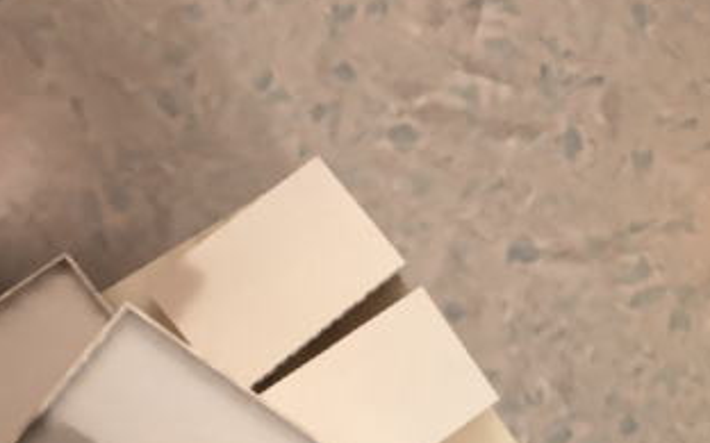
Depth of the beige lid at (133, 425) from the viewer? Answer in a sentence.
In camera coordinates, the beige lid at (133, 425) has a depth of 1.27 m.
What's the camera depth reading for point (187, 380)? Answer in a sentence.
From the look of it, point (187, 380) is 1.28 m from the camera.
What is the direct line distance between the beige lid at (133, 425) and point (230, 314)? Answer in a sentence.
The straight-line distance between the beige lid at (133, 425) and point (230, 314) is 0.40 m.
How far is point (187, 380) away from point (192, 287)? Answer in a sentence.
The distance separating point (187, 380) and point (192, 287) is roughly 0.39 m.
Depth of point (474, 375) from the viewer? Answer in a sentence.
The depth at point (474, 375) is 1.65 m.
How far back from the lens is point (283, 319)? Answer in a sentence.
Point (283, 319) is at a depth of 1.65 m.
